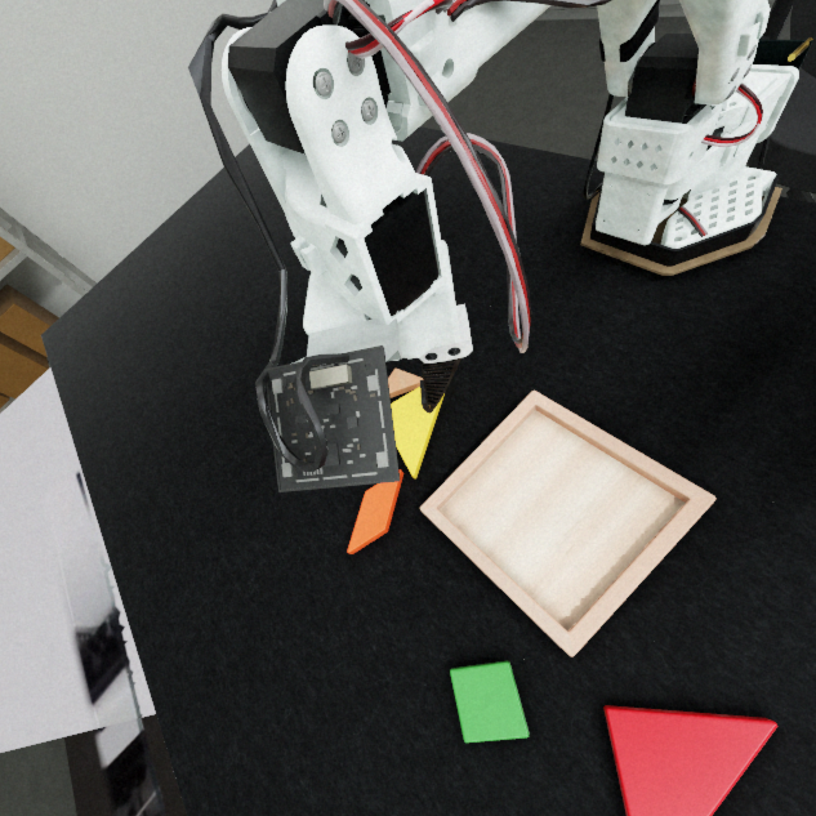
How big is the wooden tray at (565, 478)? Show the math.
Actual size ~ 12.1 cm
Edge pixels: (495, 583), (623, 442)
Size in pixels = sqrt((623 - 495)**2 + (583 - 442)**2) = 190 px
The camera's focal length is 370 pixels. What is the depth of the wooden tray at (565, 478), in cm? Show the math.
Distance from the camera = focal length * actual size / size in pixels = 370 * 12.1 / 190 = 23.6 cm
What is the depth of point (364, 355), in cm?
10.6
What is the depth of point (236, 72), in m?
0.104
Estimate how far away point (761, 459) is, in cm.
22.0
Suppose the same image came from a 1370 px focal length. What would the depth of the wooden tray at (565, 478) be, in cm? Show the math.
Distance from the camera = focal length * actual size / size in pixels = 1370 * 12.1 / 190 = 87.2 cm
